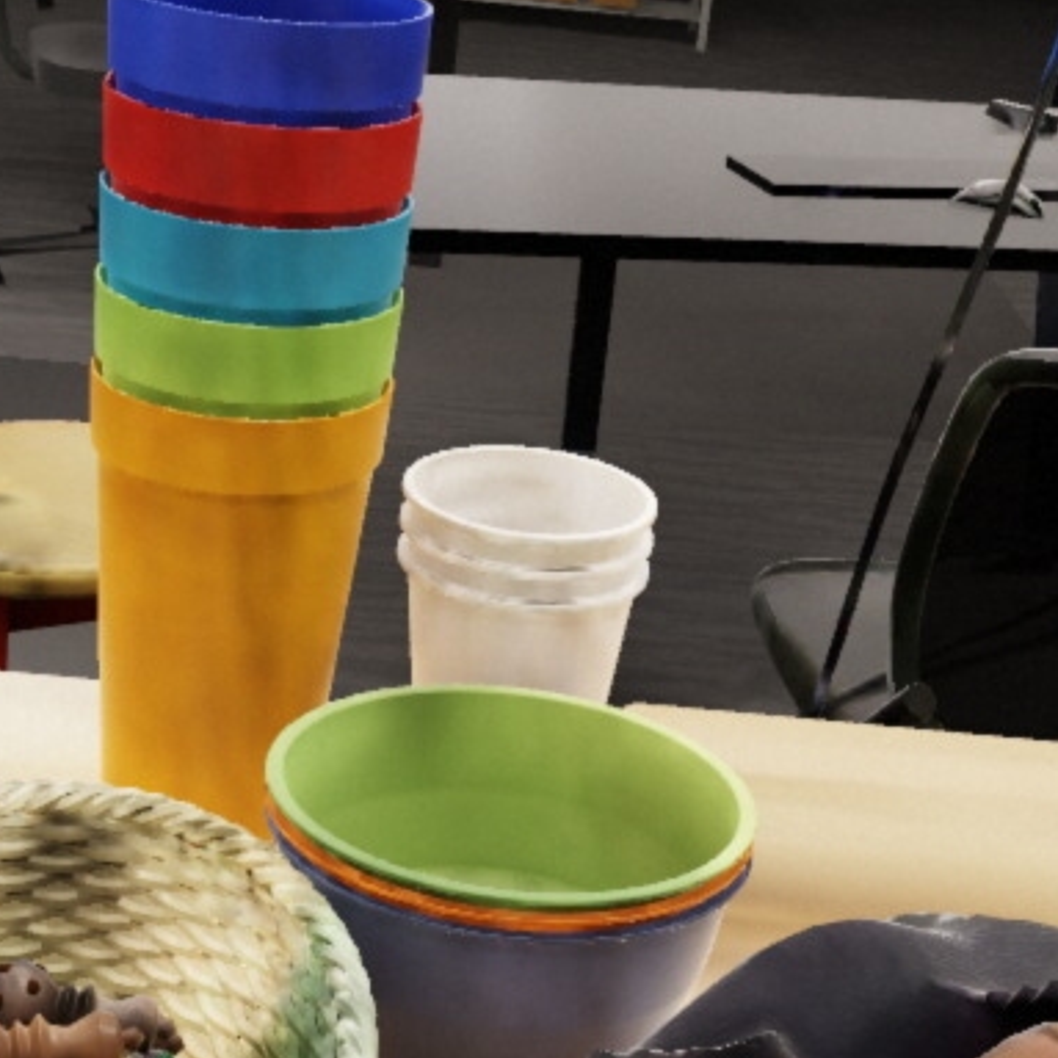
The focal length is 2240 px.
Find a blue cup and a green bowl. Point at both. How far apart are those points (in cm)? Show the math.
Blue cup: at (169, 23), depth ~ 58.7 cm
Green bowl: at (401, 780), depth ~ 67.0 cm
Offset in the image plane ~ 20.8 cm
Depth offset = 67.0 - 58.7 = 8.3 cm
Straight-line distance = sqrt(offset in the image plane**2 + depth offset**2) = sqrt(20.8**2 + 8.3**2) = 22.4 cm
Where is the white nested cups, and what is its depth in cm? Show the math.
Pixel: (523, 609)
Edges: (398, 558), (646, 583)
Span in pixels = sqrt((646 - 398)**2 + (583 - 558)**2) = 249 px
Real span ~ 7.9 cm
Distance from the camera = focal length * real span / span in pixels = 2240 * 7.9 / 249 = 71.1 cm
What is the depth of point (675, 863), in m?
0.657
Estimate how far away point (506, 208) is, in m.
2.349
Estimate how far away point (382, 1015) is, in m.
0.597
